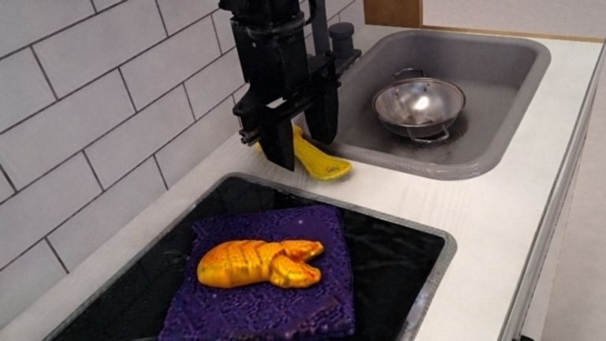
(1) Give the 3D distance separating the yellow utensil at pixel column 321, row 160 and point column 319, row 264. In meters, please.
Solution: 0.120 meters
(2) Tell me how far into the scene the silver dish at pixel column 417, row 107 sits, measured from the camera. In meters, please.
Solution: 0.542 meters
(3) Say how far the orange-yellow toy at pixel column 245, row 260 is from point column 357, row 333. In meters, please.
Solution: 0.075 meters
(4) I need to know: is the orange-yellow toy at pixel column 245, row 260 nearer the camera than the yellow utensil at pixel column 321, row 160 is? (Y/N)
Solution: Y
